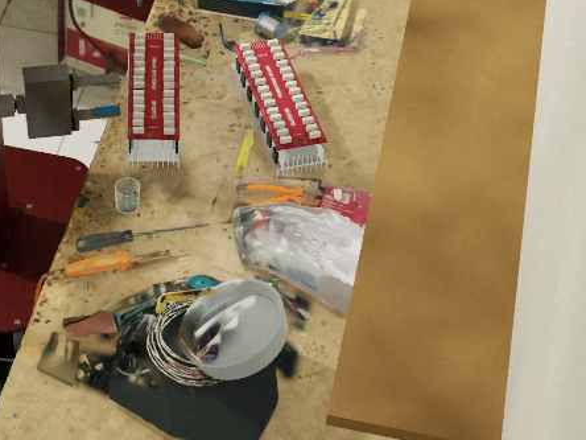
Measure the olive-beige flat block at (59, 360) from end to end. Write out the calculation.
Physical size ~ 6.4 cm
Edge pixels: (41, 356), (77, 364)
Size in pixels = sqrt((77 - 41)**2 + (364 - 356)**2) = 37 px
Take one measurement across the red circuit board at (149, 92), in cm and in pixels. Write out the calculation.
Physical size ~ 9.7 cm
Edge pixels: (128, 92), (179, 92)
Size in pixels = 179 - 128 = 51 px
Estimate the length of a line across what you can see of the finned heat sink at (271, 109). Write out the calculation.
Physical size ~ 12.1 cm
Edge pixels: (250, 119), (306, 95)
Size in pixels = sqrt((306 - 250)**2 + (119 - 95)**2) = 61 px
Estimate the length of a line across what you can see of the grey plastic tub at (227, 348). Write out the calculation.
Physical size ~ 18.3 cm
Edge pixels: (179, 340), (286, 319)
Size in pixels = sqrt((286 - 179)**2 + (340 - 319)**2) = 109 px
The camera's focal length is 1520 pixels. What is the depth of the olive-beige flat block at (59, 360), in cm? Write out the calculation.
Distance from the camera = focal length * physical size / size in pixels = 1520 * 6.4 / 37 = 262.9 cm
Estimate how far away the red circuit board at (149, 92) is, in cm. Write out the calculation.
Distance from the camera = focal length * physical size / size in pixels = 1520 * 9.7 / 51 = 289.1 cm
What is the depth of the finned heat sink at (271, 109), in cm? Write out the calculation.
Distance from the camera = focal length * physical size / size in pixels = 1520 * 12.1 / 61 = 301.5 cm
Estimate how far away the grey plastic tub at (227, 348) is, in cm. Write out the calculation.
Distance from the camera = focal length * physical size / size in pixels = 1520 * 18.3 / 109 = 255.2 cm
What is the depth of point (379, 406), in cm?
175.4
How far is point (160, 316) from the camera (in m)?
2.538
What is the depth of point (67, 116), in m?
2.835
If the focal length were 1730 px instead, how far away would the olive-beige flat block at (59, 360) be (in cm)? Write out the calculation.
Distance from the camera = focal length * physical size / size in pixels = 1730 * 6.4 / 37 = 299.2 cm
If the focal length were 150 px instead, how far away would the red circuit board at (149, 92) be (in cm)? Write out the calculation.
Distance from the camera = focal length * physical size / size in pixels = 150 * 9.7 / 51 = 28.5 cm
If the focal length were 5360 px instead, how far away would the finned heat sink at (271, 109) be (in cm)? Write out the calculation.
Distance from the camera = focal length * physical size / size in pixels = 5360 * 12.1 / 61 = 1063.2 cm
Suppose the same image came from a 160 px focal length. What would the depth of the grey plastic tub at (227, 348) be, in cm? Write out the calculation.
Distance from the camera = focal length * physical size / size in pixels = 160 * 18.3 / 109 = 26.9 cm
